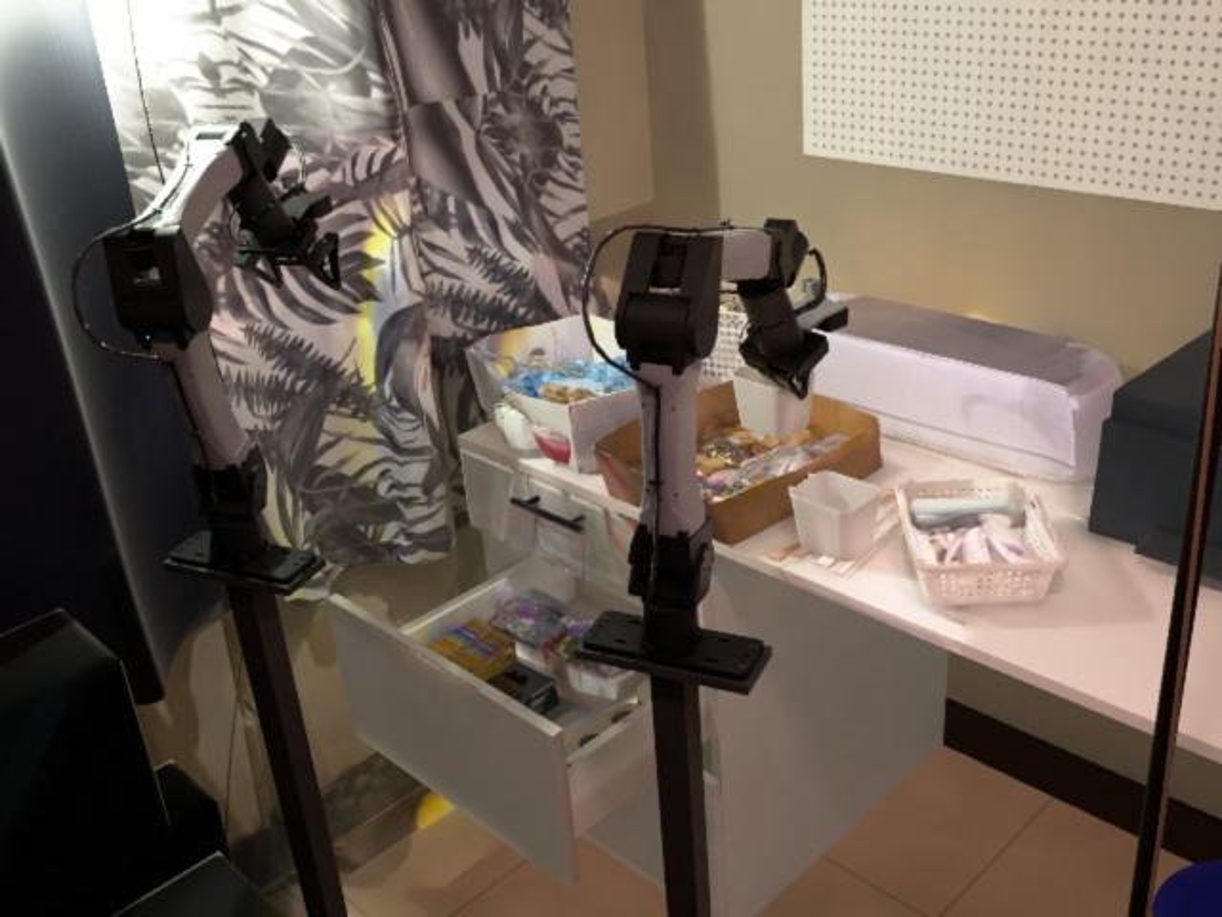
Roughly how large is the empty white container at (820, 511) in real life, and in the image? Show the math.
Physical size ≈ 10.2 cm
Opposite edges: (794, 516), (877, 516)
Apparent size = 877 - 794 = 83 px
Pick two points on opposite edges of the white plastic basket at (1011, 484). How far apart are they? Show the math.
Physical size ≈ 17.6 cm
Opposite edges: (909, 544), (1057, 537)
Apparent size = √((1057 - 909)² + (544 - 537)²) = 148 px
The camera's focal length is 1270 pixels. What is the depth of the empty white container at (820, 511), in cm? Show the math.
Distance from the camera = focal length × physical size / apparent size = 1270 × 10.2 / 83 = 156.1 cm
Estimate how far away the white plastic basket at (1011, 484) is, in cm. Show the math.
Distance from the camera = focal length × physical size / apparent size = 1270 × 17.6 / 148 = 151.0 cm
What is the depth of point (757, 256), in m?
1.431
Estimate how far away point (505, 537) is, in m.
2.020
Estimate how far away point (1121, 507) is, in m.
1.557
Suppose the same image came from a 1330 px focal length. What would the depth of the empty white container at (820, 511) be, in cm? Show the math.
Distance from the camera = focal length × physical size / apparent size = 1330 × 10.2 / 83 = 163.4 cm
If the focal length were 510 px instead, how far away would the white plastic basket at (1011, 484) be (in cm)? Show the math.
Distance from the camera = focal length × physical size / apparent size = 510 × 17.6 / 148 = 60.6 cm
